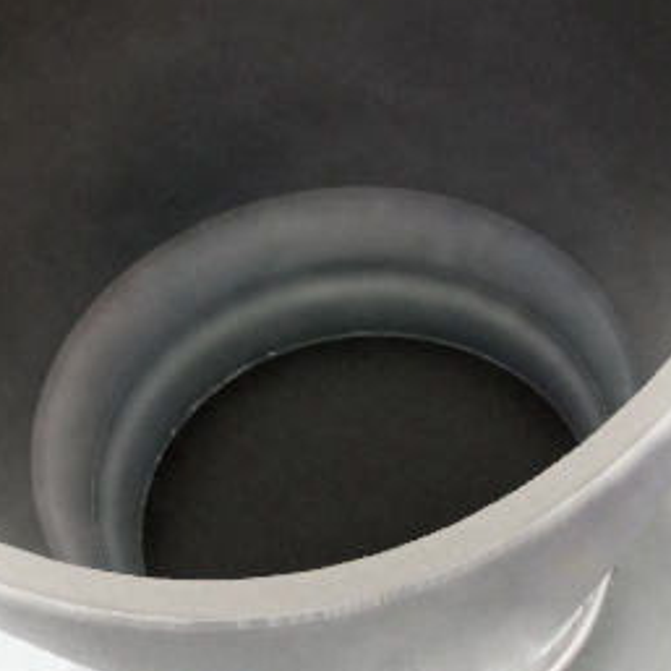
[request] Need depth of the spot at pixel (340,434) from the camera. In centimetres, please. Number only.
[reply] 11.6
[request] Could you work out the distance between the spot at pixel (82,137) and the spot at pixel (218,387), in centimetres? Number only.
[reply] 5.8
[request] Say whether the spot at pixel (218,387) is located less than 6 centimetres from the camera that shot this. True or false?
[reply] false
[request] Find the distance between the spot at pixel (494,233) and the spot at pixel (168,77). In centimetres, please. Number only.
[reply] 5.6
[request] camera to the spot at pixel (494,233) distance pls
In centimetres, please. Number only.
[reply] 9.5
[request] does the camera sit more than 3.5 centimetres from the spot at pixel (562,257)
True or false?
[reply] true
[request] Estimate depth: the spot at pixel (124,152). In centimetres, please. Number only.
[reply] 8.7
